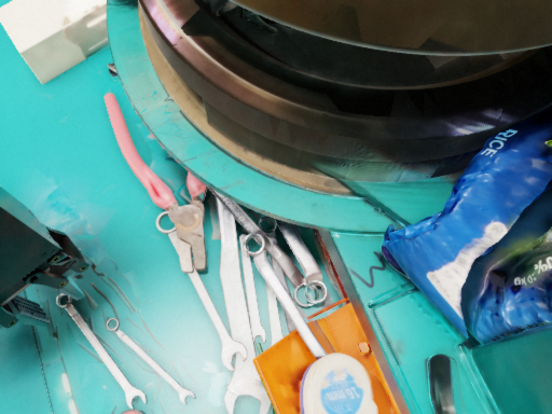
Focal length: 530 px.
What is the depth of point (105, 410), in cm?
49.0
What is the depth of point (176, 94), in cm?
43.7
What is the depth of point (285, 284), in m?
0.527
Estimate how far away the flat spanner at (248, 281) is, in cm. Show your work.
Physical size ≈ 10.3 cm
Edge pixels: (239, 236), (259, 336)
Size in pixels = √((259 - 239)² + (336 - 236)²) = 102 px
Depth = focal length × physical size / size in pixels = 530 × 10.3 / 102 = 53.5 cm
